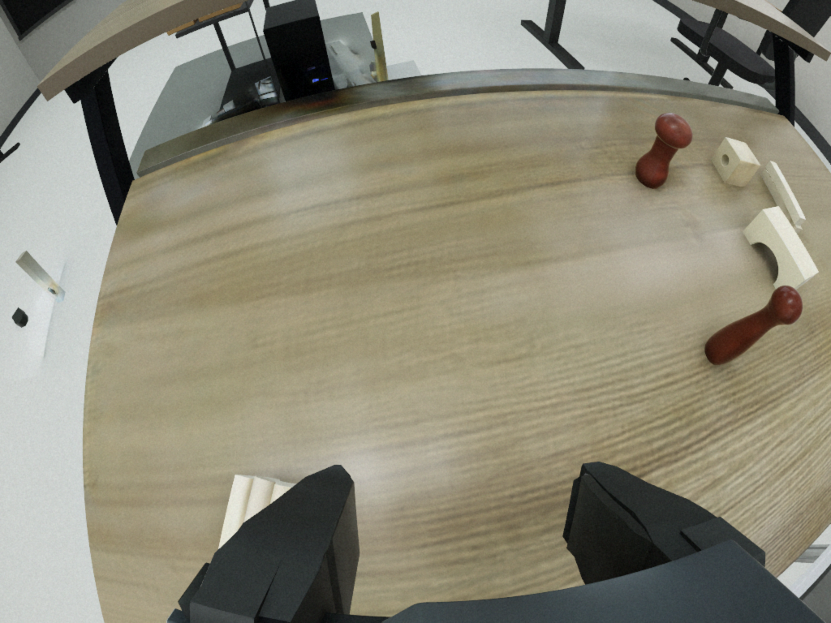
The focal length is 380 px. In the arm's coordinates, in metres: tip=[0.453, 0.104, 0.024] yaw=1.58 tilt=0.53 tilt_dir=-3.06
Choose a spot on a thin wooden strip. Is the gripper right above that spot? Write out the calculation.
Thin wooden strip: at (785, 189)
Where the gripper would land: (450, 495)
Error right in the image ≈ 0.314 m
Error up in the image ≈ 0.194 m
Image right, in the arm's axes = (cos(yaw), sin(yaw)) = (cos(1.58), sin(1.58)) = (-0.009, 1.000)
Image up, in the arm's axes = (-sin(yaw), cos(yaw)) = (-1.000, -0.009)
Move = error right × image right + error up × image up = 0.314 × (-0.009, 1.000) + 0.194 × (-1.000, -0.009) = (-0.197, 0.312) m
Target = tip + move = (0.453, 0.104) + (-0.197, 0.312) = (0.256, 0.416) m
Distance to move = √((-0.197)² + 0.312²) = 0.369 m
Lined up (within 0.02 m)? 0.369 ≥ 0.02, so no
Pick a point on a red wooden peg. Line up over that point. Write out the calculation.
Red wooden peg: at (650, 170)
Where the gripper would land: (450, 495)
Error right in the image ≈ 0.149 m
Error up in the image ≈ 0.187 m
Image right, in the arm's axes = (cos(yaw), sin(yaw)) = (cos(1.58), sin(1.58)) = (-0.009, 1.000)
Image up, in the arm's axes = (-sin(yaw), cos(yaw)) = (-1.000, -0.009)
Move = error right × image right + error up × image up = 0.149 × (-0.009, 1.000) + 0.187 × (-1.000, -0.009) = (-0.188, 0.147) m
Target = tip + move = (0.453, 0.104) + (-0.188, 0.147) = (0.265, 0.251) m
Distance to move = √((-0.188)² + 0.147²) = 0.239 m
Lined up before moving (within 0.02 m)? 0.239 ≥ 0.02, so no
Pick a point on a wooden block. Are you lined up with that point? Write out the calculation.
Wooden block: at (734, 169)
Where the gripper would land: (450, 495)
Error right in the image ≈ 0.246 m
Error up in the image ≈ 0.204 m
Image right, in the arm's axes = (cos(yaw), sin(yaw)) = (cos(1.58), sin(1.58)) = (-0.009, 1.000)
Image up, in the arm's axes = (-sin(yaw), cos(yaw)) = (-1.000, -0.009)
Move = error right × image right + error up × image up = 0.246 × (-0.009, 1.000) + 0.204 × (-1.000, -0.009) = (-0.206, 0.244) m
Target = tip + move = (0.453, 0.104) + (-0.206, 0.244) = (0.247, 0.348) m
Distance to move = √((-0.206)² + 0.244²) = 0.319 m
Lined up (within 0.02 m)? 0.319 ≥ 0.02, so no
